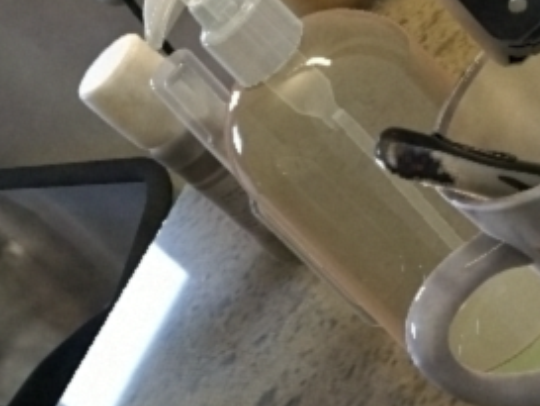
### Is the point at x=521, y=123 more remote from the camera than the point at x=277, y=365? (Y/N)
N.

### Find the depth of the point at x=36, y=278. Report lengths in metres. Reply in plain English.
About 1.81 m from the camera.

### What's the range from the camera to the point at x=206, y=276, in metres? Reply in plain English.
The camera is 0.79 m from the point at x=206, y=276.

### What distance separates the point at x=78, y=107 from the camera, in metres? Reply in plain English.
Approximately 1.63 m.

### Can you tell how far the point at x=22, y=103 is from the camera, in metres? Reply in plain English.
1.67 m or so.

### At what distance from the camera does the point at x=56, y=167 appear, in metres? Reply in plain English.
Around 1.61 m.

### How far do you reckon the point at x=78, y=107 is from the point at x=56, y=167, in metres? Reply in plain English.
Close to 0.06 m.

